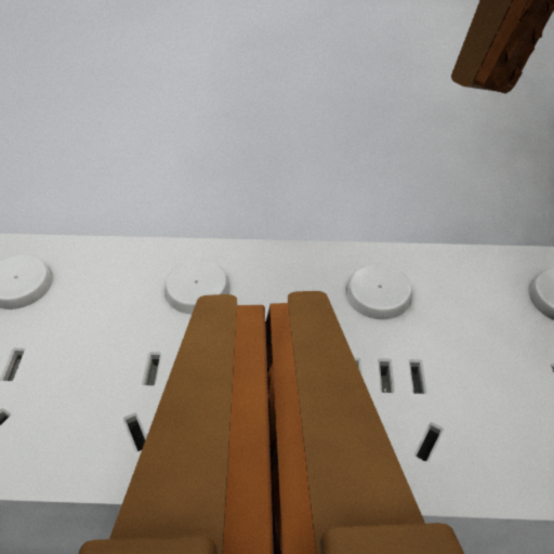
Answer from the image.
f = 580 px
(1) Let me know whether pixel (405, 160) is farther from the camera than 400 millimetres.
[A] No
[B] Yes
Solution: A
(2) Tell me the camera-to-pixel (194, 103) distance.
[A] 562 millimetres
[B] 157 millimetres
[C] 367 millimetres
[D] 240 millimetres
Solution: D
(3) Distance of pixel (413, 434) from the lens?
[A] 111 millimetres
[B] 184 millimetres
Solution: A
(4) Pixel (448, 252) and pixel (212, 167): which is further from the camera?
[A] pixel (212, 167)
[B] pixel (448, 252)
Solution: A
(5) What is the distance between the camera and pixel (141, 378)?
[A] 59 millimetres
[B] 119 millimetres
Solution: B
